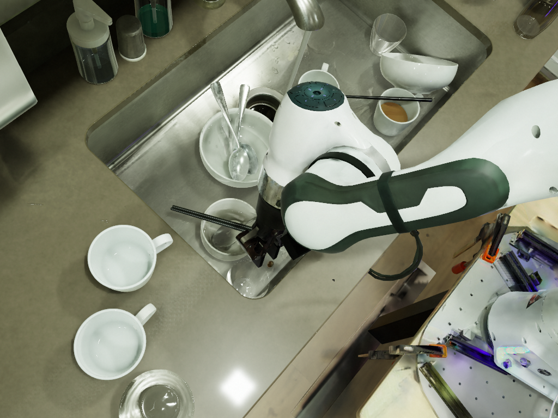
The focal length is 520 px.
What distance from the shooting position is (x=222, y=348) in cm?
76.5

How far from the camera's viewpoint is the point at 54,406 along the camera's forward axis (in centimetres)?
70.3

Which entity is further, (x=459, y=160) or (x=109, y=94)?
(x=109, y=94)

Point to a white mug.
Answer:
(118,252)

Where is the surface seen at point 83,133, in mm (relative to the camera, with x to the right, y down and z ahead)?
(-314, -121, 833)

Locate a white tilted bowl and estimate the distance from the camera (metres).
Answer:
[394,69], 1.083 metres

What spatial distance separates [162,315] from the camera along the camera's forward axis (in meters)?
0.765

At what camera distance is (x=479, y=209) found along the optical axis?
48.8 centimetres

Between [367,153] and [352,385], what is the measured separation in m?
1.240

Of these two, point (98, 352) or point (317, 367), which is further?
point (317, 367)

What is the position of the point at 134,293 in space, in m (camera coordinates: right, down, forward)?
(-0.214, 0.124, 0.768)

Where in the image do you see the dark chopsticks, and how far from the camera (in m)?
[186,213], 0.923 m

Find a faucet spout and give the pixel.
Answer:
[301,10]

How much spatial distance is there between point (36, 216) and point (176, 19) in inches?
16.69

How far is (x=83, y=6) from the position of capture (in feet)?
2.353

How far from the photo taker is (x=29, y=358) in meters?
0.716

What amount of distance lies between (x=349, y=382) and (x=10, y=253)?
1220 mm

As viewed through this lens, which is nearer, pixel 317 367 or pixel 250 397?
pixel 250 397

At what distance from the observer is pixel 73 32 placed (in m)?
0.760

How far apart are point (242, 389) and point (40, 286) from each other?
1.073 feet

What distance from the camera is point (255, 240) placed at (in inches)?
31.37
